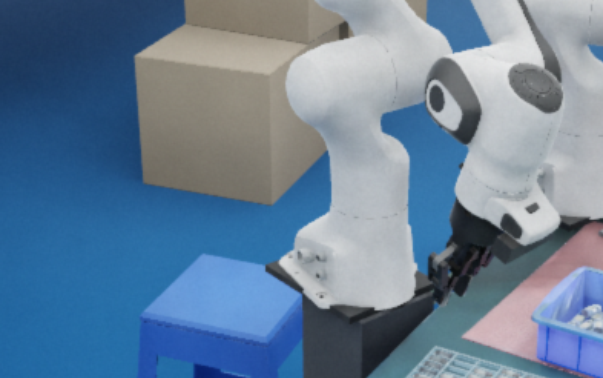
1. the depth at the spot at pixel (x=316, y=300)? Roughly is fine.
Approximately 1.9 metres
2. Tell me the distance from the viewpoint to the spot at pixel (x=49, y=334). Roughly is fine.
Approximately 3.3 metres
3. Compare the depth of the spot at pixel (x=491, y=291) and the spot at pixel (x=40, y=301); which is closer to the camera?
The spot at pixel (x=491, y=291)
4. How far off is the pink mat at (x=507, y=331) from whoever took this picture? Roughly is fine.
Approximately 1.8 metres
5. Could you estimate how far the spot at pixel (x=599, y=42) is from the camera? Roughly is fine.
Approximately 2.0 metres
